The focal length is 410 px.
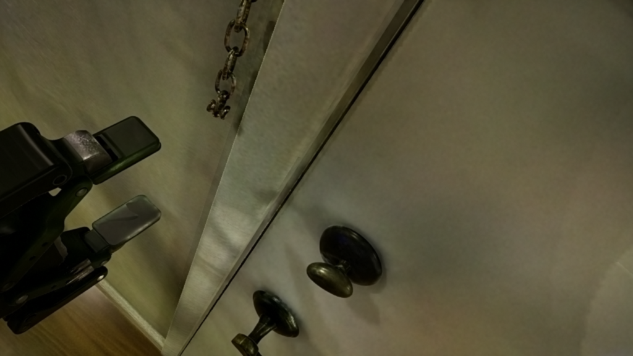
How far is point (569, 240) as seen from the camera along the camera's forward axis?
0.186 meters

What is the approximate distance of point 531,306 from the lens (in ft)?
0.738

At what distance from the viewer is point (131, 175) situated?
48.9 cm

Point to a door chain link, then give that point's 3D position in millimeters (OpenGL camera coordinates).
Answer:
[224,95], at (-58, 53, -258)

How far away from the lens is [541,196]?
0.182 metres

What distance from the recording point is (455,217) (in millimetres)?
220

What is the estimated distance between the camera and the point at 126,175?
499 millimetres

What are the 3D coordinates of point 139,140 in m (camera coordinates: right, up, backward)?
(-0.089, 0.019, -0.205)

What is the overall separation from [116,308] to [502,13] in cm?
134.3

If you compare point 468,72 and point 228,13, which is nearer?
point 468,72

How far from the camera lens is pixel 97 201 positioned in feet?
2.157

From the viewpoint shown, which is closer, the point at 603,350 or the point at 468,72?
the point at 468,72

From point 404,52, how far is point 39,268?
0.212 m

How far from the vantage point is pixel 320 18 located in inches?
7.01

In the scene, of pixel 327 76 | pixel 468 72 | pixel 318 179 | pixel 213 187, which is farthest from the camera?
pixel 213 187

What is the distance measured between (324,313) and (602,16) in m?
0.329

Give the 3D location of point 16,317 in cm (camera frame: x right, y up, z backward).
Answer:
(-17.3, -8.0, -23.4)

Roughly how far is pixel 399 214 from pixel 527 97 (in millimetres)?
106
